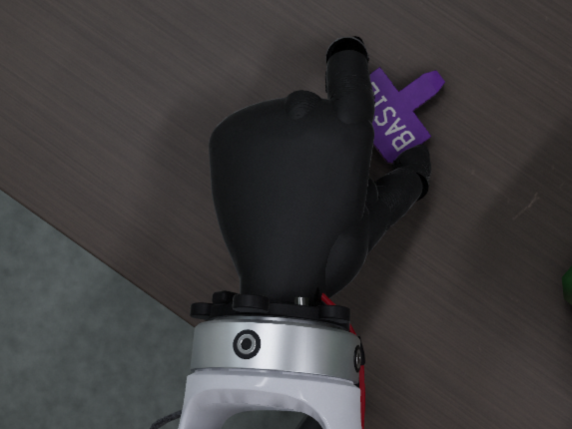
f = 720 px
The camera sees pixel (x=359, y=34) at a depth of forty-five centimetres.
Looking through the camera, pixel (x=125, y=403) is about one hundred twenty-two centimetres away.
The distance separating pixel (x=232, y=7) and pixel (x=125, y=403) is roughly ninety-two centimetres.
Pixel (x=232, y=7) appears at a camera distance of forty-five centimetres.
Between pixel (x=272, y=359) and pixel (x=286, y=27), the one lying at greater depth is pixel (x=286, y=27).
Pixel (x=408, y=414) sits forty-four centimetres from the camera.
